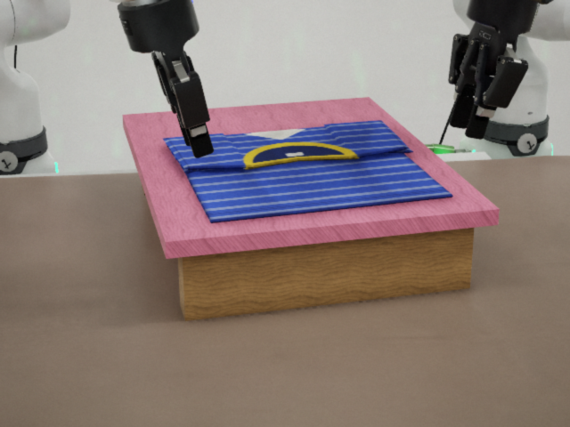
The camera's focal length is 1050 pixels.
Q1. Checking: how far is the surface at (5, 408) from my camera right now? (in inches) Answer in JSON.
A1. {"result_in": 39.7}

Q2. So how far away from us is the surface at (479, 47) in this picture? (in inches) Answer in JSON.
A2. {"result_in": 46.0}

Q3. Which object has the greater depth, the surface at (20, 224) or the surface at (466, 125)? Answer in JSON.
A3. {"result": "surface at (20, 224)"}

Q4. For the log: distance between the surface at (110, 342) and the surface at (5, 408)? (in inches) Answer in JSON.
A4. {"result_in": 6.1}

